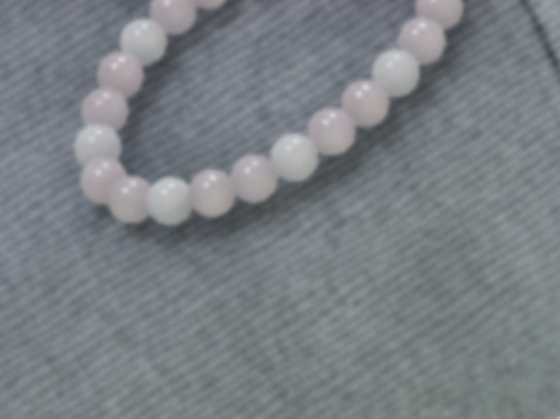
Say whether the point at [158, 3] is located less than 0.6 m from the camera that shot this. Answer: nope
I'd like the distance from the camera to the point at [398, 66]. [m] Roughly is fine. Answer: 0.95 m
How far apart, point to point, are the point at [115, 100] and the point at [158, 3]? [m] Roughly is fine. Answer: 0.02 m
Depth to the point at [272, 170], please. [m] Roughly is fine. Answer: 0.95 m
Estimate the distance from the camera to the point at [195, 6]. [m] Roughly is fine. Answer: 0.98 m
